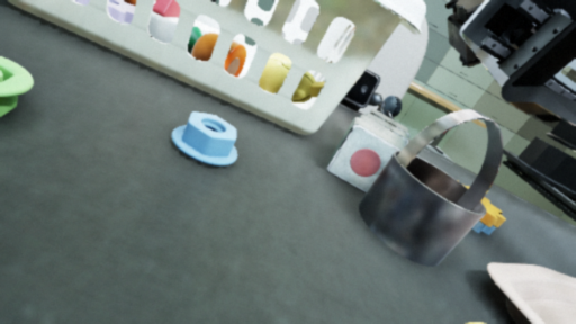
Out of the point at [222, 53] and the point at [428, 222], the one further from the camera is the point at [222, 53].
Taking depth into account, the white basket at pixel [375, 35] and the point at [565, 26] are 98mm apart.
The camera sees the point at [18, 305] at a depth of 73mm.
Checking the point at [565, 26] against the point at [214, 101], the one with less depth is the point at [565, 26].
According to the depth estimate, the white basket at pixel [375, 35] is 208mm from the camera.
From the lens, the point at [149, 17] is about 202mm away.
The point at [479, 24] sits 199mm from the camera.
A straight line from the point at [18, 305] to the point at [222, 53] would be 175mm long.
